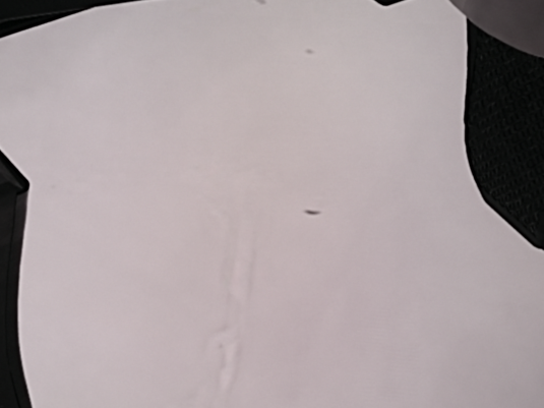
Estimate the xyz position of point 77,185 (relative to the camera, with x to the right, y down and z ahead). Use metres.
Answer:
(-0.055, -0.005, 0.422)

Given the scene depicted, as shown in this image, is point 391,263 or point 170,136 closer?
point 391,263

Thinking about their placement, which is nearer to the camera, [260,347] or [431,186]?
[260,347]

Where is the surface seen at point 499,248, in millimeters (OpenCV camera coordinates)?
(61, 12, 397)

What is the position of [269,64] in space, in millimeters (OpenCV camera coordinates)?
(-1, -42, 445)

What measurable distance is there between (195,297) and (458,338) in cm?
7.0

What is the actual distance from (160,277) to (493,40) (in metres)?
0.165

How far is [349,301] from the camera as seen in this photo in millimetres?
390

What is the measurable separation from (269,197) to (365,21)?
0.239 ft

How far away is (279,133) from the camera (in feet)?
1.403

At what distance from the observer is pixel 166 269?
40.1cm

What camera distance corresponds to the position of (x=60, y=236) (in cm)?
41.1

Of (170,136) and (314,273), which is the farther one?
(170,136)

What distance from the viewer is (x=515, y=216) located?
0.270 meters

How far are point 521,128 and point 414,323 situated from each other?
0.437 feet

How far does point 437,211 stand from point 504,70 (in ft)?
0.495

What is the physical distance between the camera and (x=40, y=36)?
0.460m

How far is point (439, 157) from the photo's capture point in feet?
1.370

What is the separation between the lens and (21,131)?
43.6cm

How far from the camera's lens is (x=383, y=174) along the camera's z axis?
0.415m

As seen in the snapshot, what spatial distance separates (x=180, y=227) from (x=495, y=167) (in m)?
0.156
